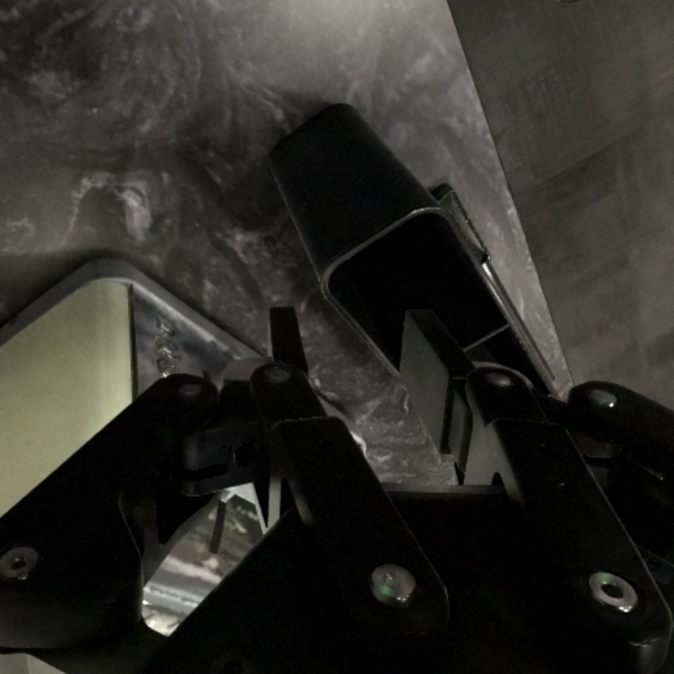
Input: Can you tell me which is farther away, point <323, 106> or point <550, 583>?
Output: It's point <323, 106>.
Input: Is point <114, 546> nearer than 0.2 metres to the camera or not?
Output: yes
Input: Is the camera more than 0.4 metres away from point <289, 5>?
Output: no
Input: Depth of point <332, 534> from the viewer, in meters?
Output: About 0.083 metres.
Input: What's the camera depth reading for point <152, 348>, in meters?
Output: It's about 0.305 metres away.
